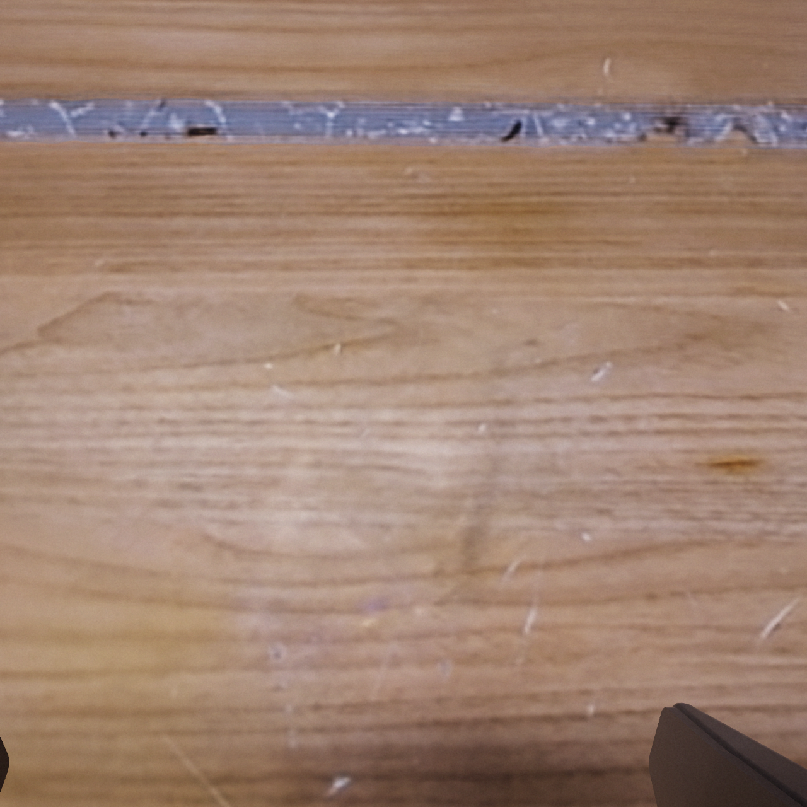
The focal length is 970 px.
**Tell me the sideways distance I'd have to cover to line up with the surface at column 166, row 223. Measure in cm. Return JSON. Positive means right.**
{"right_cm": -7.3}

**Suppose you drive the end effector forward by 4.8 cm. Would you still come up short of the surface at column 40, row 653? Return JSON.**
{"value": true}

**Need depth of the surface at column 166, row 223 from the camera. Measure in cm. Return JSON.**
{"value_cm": 33.2}

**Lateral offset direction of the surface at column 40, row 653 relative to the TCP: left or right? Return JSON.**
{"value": "left"}

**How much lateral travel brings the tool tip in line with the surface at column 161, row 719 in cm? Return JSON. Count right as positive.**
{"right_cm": -5.5}

